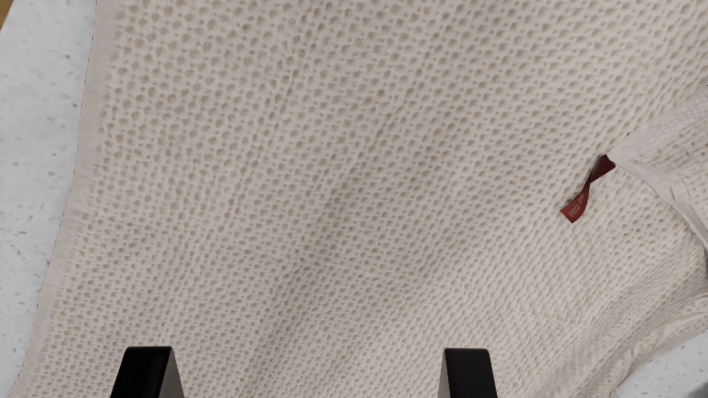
Estimate the real-world distance between pixel [385, 164] and pixel [238, 353].
~133 mm

What depth does the camera see pixel [430, 247] at?
~320 mm

How much is the distance from pixel [436, 333] to pixel [32, 322]?
~198 mm

What is the depth value of pixel [401, 210]?
~305 mm

Which one is closer up, pixel [385, 164] or pixel [676, 285]?
pixel [385, 164]

Using depth, how far is pixel [676, 285] from pixel [430, 247]?
~131 mm

i need the depth for pixel [32, 322]
~331 mm

